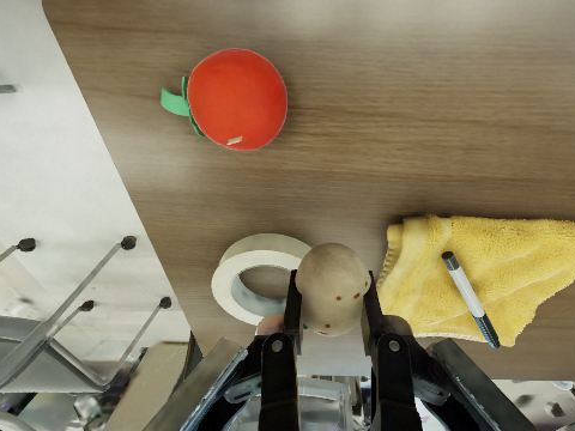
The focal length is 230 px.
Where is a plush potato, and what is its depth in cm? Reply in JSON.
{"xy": [336, 273], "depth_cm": 10.6}
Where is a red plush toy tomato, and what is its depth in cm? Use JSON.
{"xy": [238, 102], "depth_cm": 11.3}
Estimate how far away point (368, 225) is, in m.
0.214
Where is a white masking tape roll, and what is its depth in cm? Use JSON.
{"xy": [289, 254], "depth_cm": 20.2}
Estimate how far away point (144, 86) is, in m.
0.156
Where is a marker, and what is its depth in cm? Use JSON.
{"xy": [462, 281], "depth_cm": 20.4}
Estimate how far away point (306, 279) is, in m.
0.111
